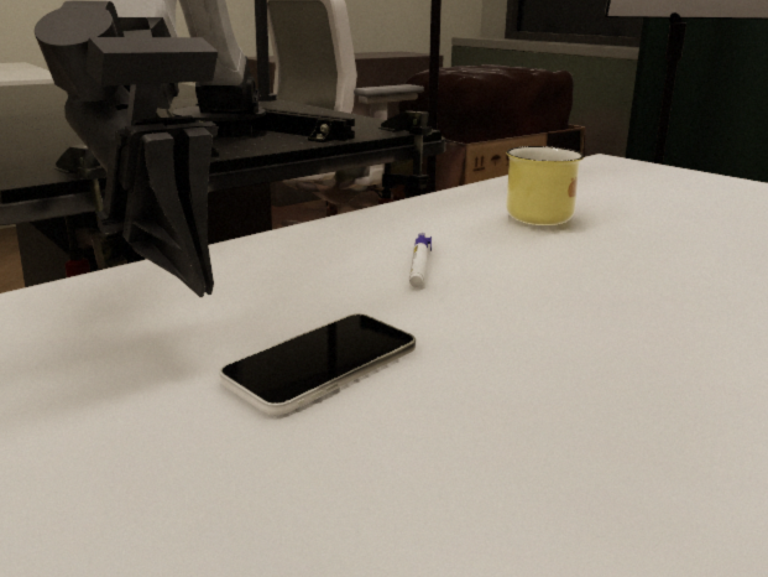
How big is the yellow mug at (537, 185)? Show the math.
Actual size ≈ 8.7 cm
Edge pixels: (507, 185), (577, 185)
Size in pixels = 577 − 507 = 70 px
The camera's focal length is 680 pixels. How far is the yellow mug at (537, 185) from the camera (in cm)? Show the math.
Distance = focal length × actual size / size in pixels = 680 × 8.7 / 70 = 84.5 cm
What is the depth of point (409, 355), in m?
0.545
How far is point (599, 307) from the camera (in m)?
0.637
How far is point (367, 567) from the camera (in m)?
0.338
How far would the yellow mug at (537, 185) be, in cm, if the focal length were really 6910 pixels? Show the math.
Distance = focal length × actual size / size in pixels = 6910 × 8.7 / 70 = 858.8 cm
